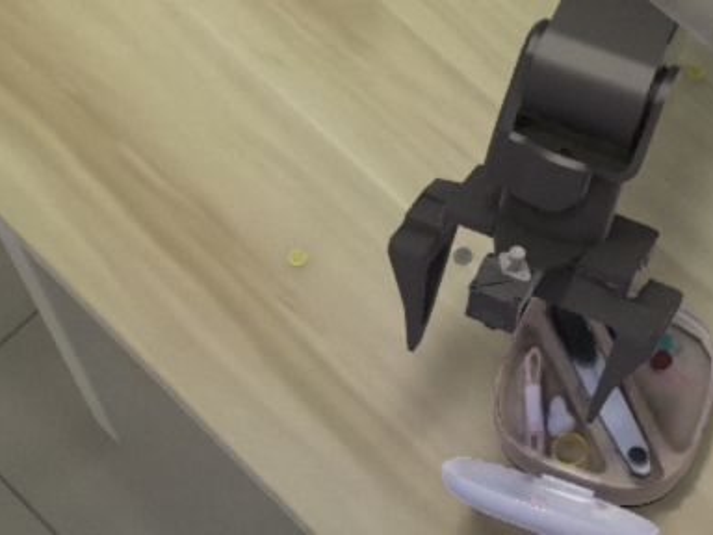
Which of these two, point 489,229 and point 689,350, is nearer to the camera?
point 489,229

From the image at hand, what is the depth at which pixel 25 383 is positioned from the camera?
6.710 feet

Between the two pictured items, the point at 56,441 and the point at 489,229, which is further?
the point at 56,441

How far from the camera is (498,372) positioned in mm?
1177

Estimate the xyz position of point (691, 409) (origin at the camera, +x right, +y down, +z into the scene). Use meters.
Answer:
(0.186, 0.079, 1.168)

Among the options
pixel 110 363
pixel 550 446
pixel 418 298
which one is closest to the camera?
pixel 418 298

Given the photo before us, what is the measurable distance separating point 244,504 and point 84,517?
0.152 meters

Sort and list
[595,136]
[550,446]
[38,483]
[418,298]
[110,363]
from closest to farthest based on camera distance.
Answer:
[595,136] < [418,298] < [550,446] < [110,363] < [38,483]

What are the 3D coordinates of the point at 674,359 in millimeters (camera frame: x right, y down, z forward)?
(179, 52, 1181)

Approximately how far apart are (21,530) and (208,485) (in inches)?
7.14

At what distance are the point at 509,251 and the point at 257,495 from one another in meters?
1.038

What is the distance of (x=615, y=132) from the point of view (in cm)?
101.3

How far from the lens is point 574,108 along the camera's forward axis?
1.013m

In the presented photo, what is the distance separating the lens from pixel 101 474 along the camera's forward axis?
200.0 centimetres

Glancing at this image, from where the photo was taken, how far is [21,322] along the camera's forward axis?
2.073m

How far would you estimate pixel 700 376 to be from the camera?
117.6 cm

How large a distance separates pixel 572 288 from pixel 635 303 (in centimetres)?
3.2

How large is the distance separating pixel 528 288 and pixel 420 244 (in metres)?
0.106

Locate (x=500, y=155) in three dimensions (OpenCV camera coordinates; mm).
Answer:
(71, -55, 1037)

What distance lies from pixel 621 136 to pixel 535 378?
0.698 feet

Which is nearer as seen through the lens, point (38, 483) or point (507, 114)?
point (507, 114)

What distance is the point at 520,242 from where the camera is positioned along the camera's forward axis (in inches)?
40.78

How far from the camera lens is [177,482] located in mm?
1991
